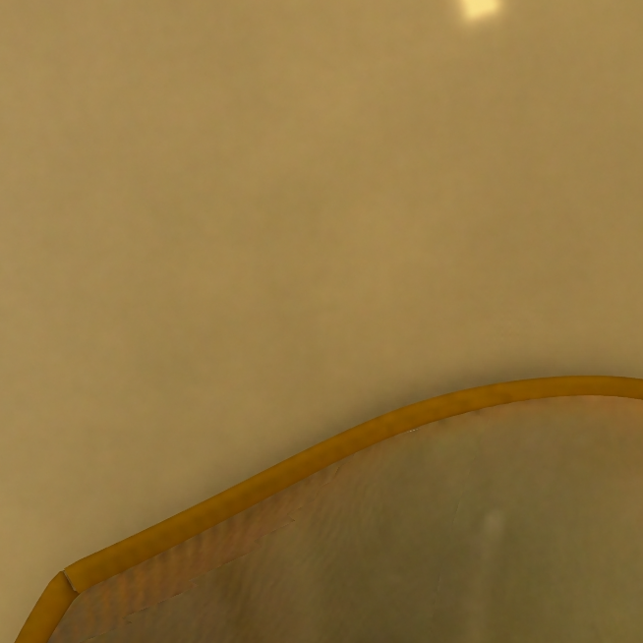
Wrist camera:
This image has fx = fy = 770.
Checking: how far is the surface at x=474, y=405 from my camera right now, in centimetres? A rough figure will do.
10 centimetres.
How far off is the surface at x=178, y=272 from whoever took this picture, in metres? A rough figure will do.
0.12 metres.
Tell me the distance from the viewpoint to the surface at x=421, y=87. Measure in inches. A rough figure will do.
5 inches.
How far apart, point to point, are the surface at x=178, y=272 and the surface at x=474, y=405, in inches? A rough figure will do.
2 inches.
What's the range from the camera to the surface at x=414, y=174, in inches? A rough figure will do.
5 inches.
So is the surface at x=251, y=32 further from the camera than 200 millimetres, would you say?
No.
